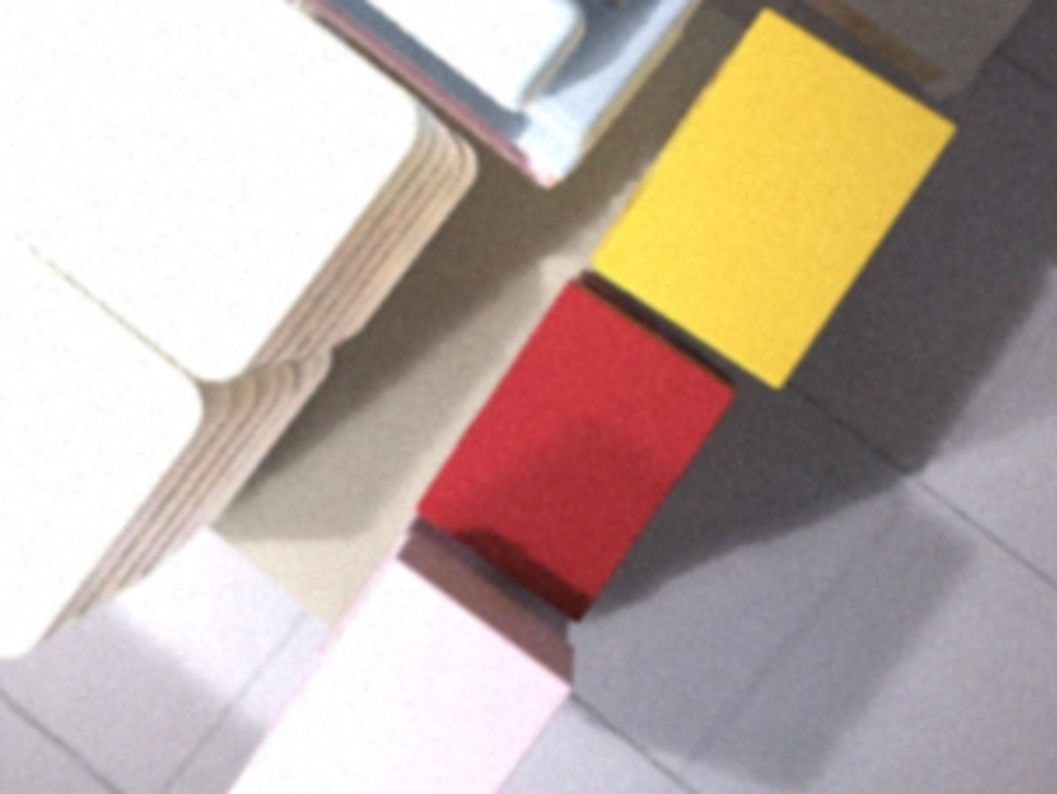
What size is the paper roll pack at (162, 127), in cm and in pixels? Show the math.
Real size ≈ 40.7 cm
Opposite edges: (28, 24), (342, 265)
Size in the image = sqrt((342 - 28)^2 + (265 - 24)^2) = 396 px
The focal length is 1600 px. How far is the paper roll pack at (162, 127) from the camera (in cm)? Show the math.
Distance = focal length * real size / size in the image = 1600 * 40.7 / 396 = 164.4 cm
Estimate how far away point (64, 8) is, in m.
1.640
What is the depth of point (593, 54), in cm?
163.9
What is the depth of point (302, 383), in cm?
216.5
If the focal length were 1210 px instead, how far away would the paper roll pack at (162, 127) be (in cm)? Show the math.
Distance = focal length * real size / size in the image = 1210 * 40.7 / 396 = 124.4 cm
